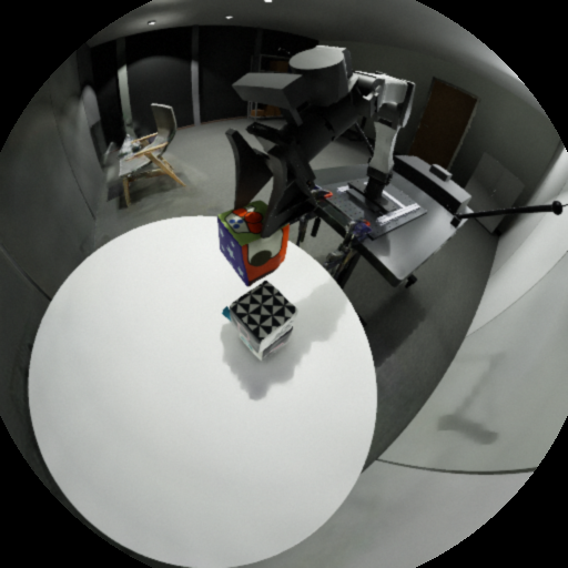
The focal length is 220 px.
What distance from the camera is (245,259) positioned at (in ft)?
0.90

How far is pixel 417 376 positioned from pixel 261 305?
1338mm

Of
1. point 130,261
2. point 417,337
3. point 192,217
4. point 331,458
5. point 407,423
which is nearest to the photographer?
point 331,458

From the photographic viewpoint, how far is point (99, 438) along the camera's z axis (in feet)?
0.85

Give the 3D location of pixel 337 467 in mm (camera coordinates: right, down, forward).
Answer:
(105, 359, 305)

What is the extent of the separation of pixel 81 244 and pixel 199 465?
1859 millimetres

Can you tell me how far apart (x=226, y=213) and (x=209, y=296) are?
27.2 cm

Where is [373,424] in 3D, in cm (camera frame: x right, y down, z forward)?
(18.8, 29.5, 36.0)

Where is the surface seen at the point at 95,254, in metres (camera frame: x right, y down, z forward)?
(-0.650, -0.102, 0.541)

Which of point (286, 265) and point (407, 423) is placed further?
point (407, 423)

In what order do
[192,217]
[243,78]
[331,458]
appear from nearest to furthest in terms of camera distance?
1. [243,78]
2. [331,458]
3. [192,217]

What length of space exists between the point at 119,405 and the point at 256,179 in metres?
0.52

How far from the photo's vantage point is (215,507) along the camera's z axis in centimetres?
23.3

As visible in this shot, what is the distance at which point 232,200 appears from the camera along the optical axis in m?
1.98

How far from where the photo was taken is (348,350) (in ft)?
1.50

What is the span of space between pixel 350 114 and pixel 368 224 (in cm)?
47.1

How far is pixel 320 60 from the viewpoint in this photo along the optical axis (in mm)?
126

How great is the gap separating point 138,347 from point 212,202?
183.8cm

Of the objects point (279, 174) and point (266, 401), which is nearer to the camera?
point (279, 174)

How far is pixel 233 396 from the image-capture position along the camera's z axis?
14.87 inches

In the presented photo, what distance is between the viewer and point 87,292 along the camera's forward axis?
18.03 inches

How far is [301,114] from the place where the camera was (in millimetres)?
198

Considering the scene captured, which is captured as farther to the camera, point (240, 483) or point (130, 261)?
point (130, 261)
